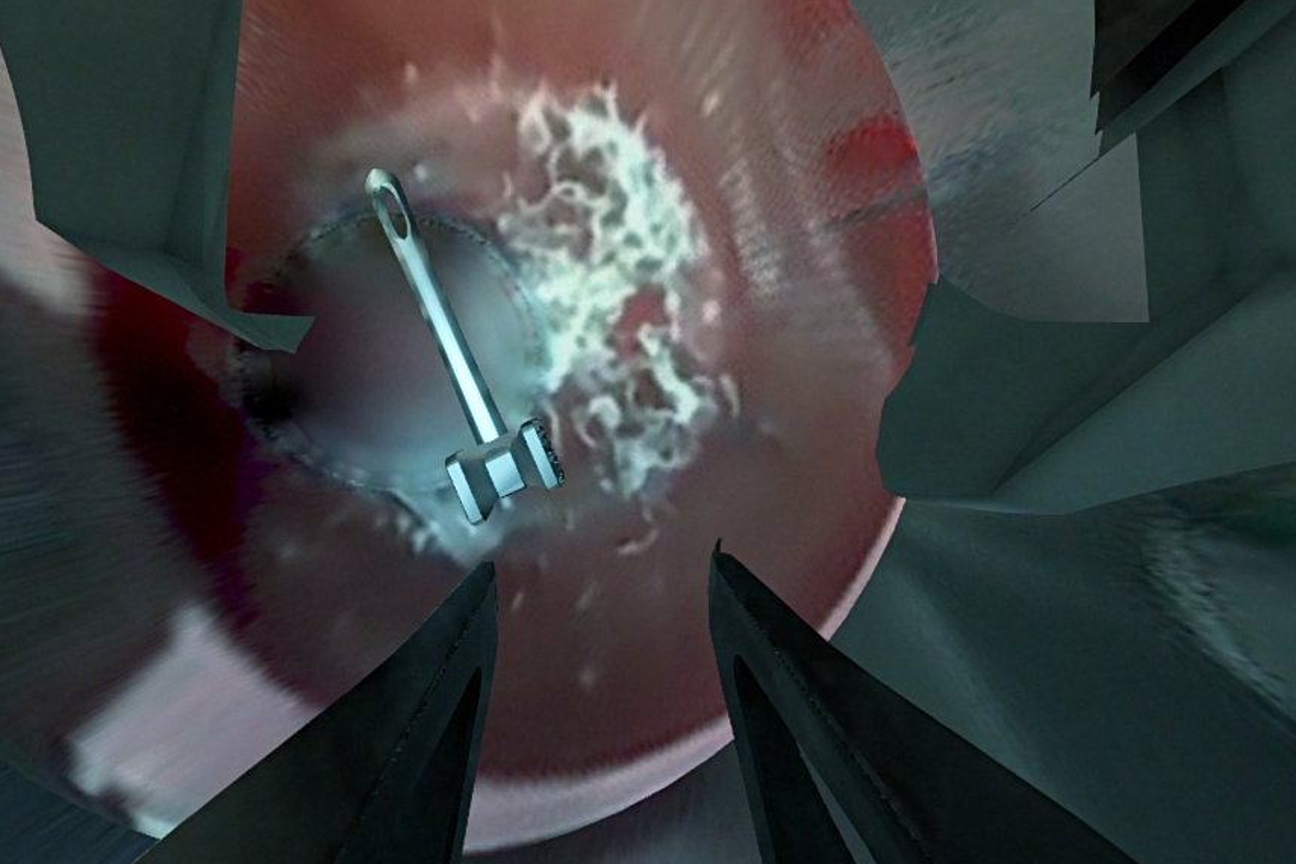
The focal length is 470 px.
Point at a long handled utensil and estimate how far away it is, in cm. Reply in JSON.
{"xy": [476, 389], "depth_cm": 29.7}
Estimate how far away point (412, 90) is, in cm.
29.1
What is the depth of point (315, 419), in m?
0.312
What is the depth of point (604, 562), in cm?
30.5
